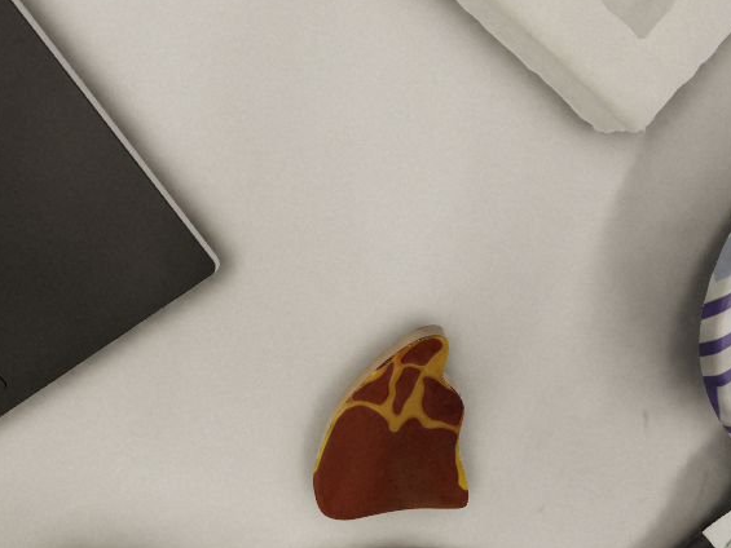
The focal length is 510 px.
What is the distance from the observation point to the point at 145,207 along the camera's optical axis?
0.172m

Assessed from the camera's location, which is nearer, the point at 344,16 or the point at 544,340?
the point at 344,16

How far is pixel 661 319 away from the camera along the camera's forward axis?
0.194 m

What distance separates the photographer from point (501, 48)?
17.0 cm

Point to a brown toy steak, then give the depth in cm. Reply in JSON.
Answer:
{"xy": [397, 447], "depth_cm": 19.8}

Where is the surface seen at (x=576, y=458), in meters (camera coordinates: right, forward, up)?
(0.091, 0.211, -0.080)

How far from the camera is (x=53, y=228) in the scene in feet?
0.570

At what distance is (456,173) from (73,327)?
0.148 m

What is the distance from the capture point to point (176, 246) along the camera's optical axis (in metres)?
0.175

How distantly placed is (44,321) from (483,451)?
17.9 centimetres

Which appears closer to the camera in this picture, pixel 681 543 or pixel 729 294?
pixel 729 294

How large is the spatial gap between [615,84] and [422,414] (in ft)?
0.416

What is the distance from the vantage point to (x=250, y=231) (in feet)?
0.613

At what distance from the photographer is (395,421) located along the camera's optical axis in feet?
0.638

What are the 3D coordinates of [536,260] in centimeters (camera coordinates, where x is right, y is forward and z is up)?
(6.4, 18.9, 0.4)

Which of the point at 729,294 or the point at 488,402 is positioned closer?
the point at 729,294

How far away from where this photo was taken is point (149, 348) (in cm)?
20.0

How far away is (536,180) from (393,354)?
0.080 m
